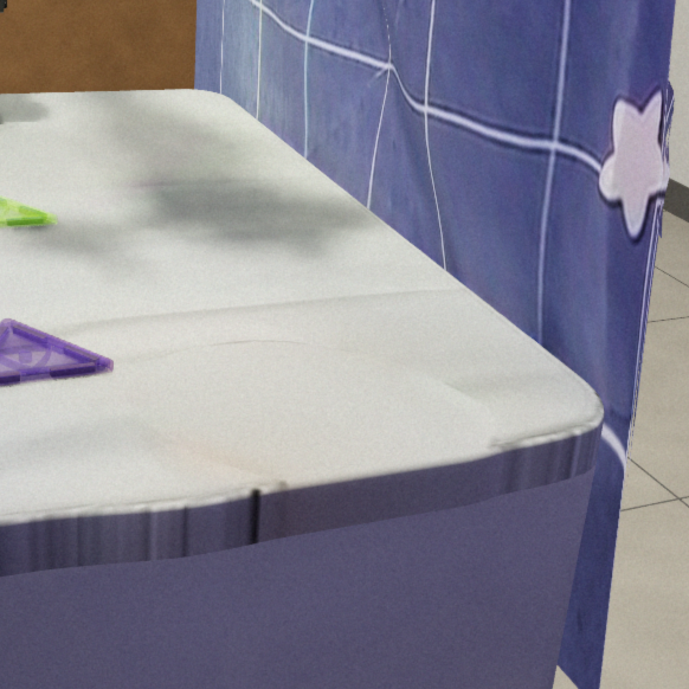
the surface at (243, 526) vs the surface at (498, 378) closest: surface at (243, 526)
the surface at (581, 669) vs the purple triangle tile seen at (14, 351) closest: purple triangle tile seen at (14, 351)
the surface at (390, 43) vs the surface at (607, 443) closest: surface at (607, 443)
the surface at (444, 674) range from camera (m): 0.632
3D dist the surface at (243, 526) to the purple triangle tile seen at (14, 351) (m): 0.158
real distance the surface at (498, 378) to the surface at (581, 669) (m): 0.199
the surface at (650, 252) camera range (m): 0.608
